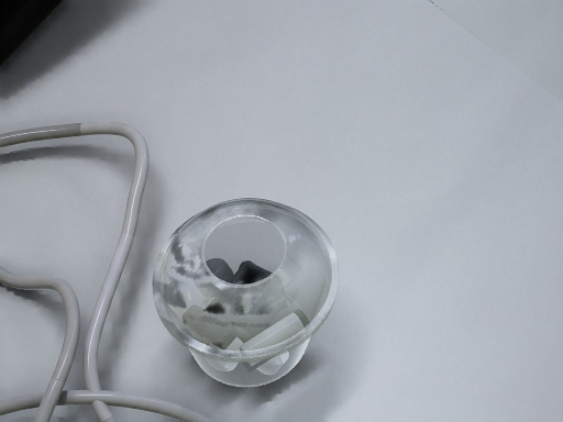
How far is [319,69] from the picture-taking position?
3.771 ft

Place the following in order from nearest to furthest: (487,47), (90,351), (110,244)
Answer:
1. (90,351)
2. (110,244)
3. (487,47)

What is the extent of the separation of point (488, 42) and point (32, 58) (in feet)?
0.983

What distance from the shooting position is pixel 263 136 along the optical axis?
1.120 m

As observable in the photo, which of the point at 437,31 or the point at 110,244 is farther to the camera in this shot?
the point at 437,31

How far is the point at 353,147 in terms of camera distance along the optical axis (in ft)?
3.657

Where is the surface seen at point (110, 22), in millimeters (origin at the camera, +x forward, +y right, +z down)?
(1174, -114, -125)

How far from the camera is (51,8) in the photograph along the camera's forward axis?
116.5 cm

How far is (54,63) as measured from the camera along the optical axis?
1.156 metres

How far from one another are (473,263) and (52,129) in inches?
10.77

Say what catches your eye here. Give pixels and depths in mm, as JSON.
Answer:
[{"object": "coiled power cable", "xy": [90, 347], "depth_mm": 994}]

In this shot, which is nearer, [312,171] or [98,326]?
[98,326]

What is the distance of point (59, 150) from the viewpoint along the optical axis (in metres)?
1.117

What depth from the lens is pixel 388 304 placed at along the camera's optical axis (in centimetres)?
105.1

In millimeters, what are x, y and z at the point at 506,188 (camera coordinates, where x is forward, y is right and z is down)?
(1096, 139, -14)

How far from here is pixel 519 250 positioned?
3.514 feet

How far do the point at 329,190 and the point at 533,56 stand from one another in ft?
0.560

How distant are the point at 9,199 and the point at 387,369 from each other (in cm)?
26.1
